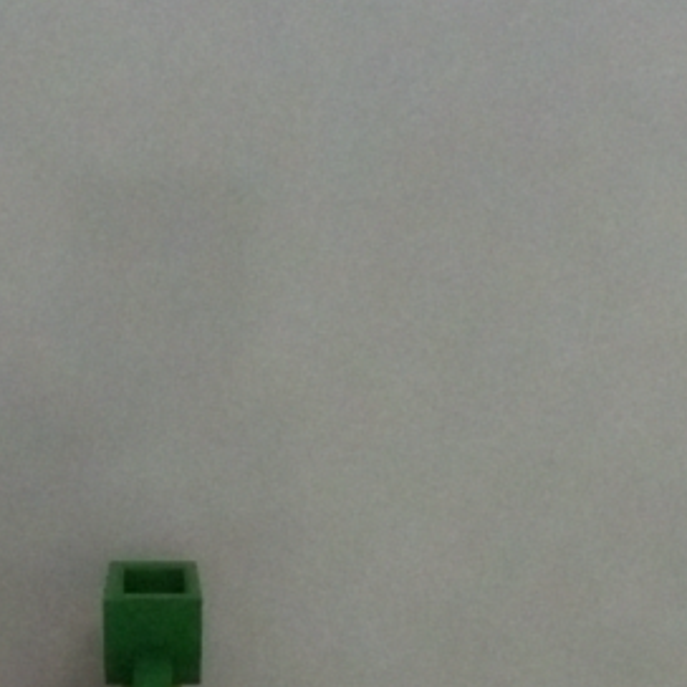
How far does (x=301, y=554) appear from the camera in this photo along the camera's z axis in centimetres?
20.7

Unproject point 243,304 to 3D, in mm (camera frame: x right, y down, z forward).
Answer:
(-37, -11, 199)

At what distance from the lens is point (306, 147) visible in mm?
208

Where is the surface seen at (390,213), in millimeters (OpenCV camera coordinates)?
(9, -38, 219)

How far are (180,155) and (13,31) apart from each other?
59 mm

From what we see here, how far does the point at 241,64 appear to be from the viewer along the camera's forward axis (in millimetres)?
200

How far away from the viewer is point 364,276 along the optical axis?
0.707ft

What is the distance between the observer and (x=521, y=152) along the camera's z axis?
9.27 inches

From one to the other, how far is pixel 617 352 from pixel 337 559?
125mm

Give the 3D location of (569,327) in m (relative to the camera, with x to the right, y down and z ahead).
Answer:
(0.073, 0.002, 0.245)

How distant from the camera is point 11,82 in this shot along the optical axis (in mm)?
173

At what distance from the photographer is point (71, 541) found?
0.173 metres

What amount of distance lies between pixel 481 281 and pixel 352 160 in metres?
0.061

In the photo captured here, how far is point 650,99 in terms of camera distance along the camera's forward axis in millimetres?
252

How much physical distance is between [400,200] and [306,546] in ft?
0.404

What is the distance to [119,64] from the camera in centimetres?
18.5
